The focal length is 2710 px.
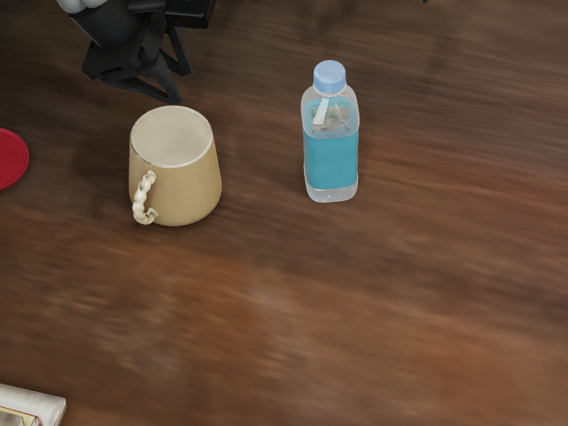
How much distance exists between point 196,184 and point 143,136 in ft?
0.271

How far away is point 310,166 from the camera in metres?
2.665

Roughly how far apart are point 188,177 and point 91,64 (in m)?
0.155

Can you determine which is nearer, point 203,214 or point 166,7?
point 166,7

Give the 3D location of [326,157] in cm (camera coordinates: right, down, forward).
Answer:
(4.2, -5.5, 264.8)

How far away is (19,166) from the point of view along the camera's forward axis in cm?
274.5

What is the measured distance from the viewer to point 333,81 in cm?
258.4

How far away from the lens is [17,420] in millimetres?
2470

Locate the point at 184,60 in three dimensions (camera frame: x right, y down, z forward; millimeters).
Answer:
(-97, -149, 2640)

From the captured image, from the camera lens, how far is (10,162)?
274.9 cm

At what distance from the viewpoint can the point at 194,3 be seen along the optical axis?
252.3cm

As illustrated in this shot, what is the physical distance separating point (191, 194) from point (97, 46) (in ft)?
0.591

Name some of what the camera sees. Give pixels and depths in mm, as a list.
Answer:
- cream mug (161, 178): 2641 mm
- clear water bottle (339, 145): 2636 mm

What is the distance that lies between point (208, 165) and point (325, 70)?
15.7cm

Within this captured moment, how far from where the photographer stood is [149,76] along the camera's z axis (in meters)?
2.581

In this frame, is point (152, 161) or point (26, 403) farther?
point (152, 161)

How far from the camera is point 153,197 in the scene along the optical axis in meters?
2.664

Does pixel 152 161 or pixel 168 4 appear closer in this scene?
pixel 168 4
